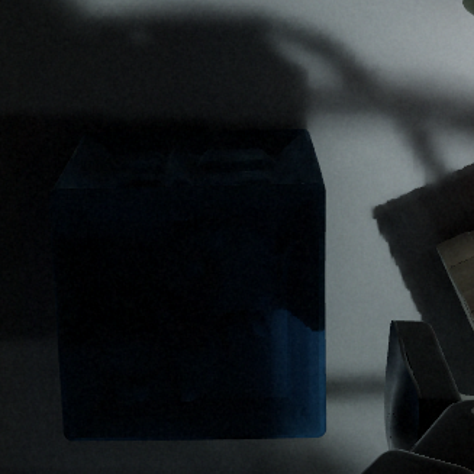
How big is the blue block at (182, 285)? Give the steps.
Actual size ~ 5.3 cm
Endpoints: (53, 287), (324, 283)
Size in pixels = sqrt((324 - 53)**2 + (287 - 283)**2) = 271 px
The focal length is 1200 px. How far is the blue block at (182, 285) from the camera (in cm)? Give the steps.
Distance from the camera = focal length * actual size / size in pixels = 1200 * 5.3 / 271 = 23.5 cm
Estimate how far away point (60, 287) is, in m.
0.23
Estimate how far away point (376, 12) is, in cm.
27.5
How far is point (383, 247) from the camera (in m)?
0.29
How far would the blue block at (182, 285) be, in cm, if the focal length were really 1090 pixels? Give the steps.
Distance from the camera = focal length * actual size / size in pixels = 1090 * 5.3 / 271 = 21.3 cm
